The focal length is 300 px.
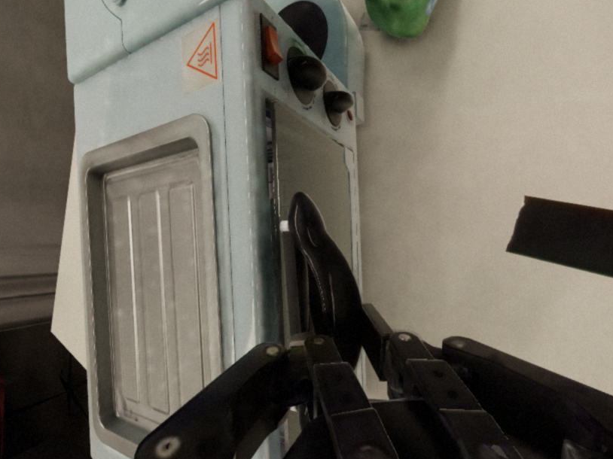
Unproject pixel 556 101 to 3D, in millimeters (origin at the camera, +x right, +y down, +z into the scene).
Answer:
(202, -105, 263)

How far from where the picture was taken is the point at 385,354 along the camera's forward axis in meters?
0.131

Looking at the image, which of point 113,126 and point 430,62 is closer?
point 113,126

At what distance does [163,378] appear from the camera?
8.09 inches

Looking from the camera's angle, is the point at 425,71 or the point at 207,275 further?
the point at 425,71

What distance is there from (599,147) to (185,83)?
0.308m

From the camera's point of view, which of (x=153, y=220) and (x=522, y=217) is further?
(x=522, y=217)

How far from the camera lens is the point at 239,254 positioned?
0.531 feet

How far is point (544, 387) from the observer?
0.092m

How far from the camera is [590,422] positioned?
8.1 cm

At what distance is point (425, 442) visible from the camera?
0.246 ft

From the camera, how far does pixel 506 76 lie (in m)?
0.279

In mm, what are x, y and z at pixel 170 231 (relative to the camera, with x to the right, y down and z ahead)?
(-93, 1, 201)

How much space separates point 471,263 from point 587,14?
0.701 feet

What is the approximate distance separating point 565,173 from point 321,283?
240mm

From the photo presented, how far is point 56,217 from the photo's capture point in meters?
0.888

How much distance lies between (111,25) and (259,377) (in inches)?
9.72
